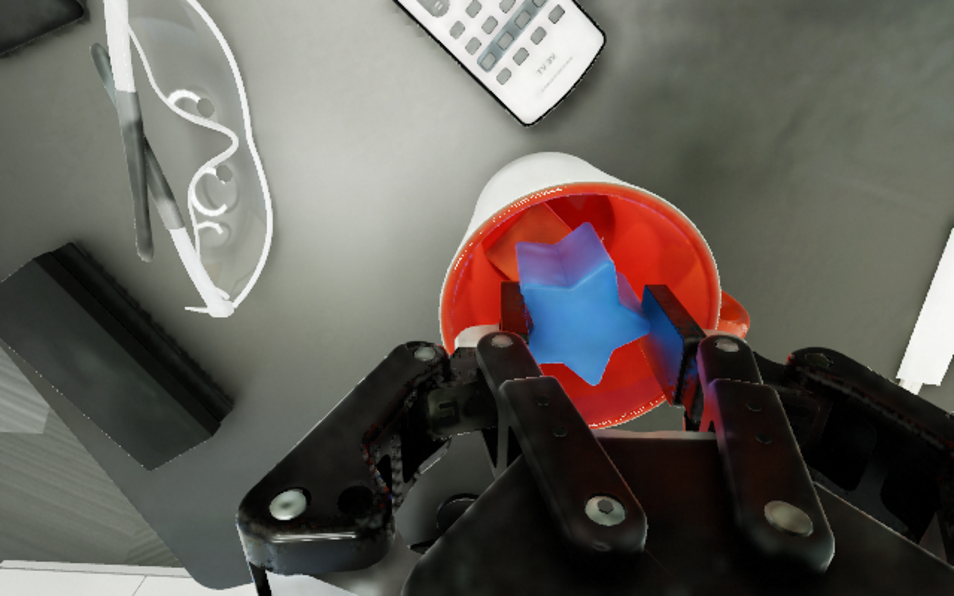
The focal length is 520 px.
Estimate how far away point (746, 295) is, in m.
0.286
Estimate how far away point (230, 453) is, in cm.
33.8
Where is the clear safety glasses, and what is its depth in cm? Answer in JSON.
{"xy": [190, 39], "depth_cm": 23.1}
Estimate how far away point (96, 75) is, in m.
0.245
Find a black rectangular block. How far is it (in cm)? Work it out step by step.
Location: (61, 338)
Edge pixels: (16, 269), (190, 449)
Apparent size = √((190 - 16)² + (449 - 269)²) = 250 px
True size ≈ 12.4 cm
Distance from the camera = focal length × true size / apparent size = 520 × 12.4 / 250 = 25.8 cm
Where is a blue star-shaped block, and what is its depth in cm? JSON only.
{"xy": [562, 279], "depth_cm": 16.1}
